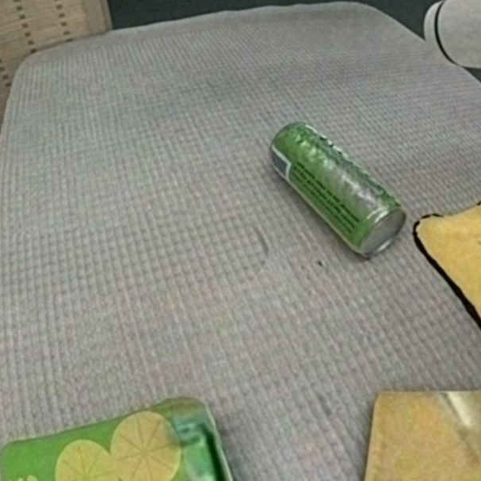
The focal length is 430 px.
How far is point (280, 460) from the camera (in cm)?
25.6
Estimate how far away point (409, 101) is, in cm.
54.8
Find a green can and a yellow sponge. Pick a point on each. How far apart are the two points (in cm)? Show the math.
Green can: pixel (315, 164), depth ≈ 37.2 cm
Yellow sponge: pixel (406, 445), depth ≈ 23.8 cm
Gap across the image ≈ 19.8 cm
Depth gap = 37.2 − 23.8 = 13.4 cm
Distance = √(gap across the image² + depth gap²) = √(19.8² + 13.4²) = 23.9 cm
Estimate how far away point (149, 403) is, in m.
0.28
